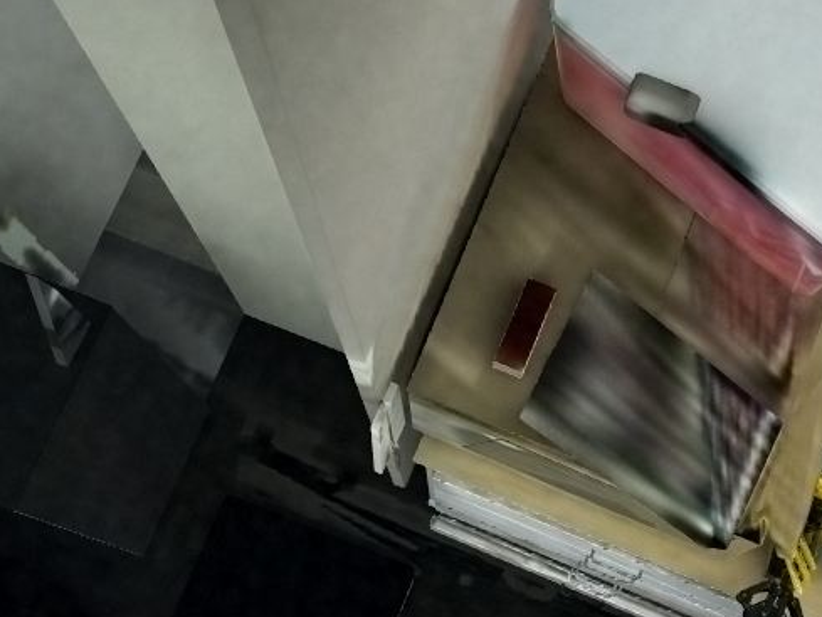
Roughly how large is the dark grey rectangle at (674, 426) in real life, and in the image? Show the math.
Physical size ≈ 39.1 cm
Edges: (556, 343), (756, 484)
Apparent size = sqrt((756 - 556)^2 + (484 - 343)^2) = 245 px
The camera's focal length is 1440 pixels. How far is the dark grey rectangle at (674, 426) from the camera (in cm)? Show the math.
Distance from the camera = focal length * physical size / apparent size = 1440 * 39.1 / 245 = 229.8 cm
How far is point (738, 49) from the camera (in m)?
2.149
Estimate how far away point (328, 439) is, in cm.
346.6
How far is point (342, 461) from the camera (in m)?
3.456
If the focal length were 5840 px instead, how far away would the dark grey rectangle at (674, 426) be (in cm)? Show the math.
Distance from the camera = focal length * physical size / apparent size = 5840 * 39.1 / 245 = 932.0 cm
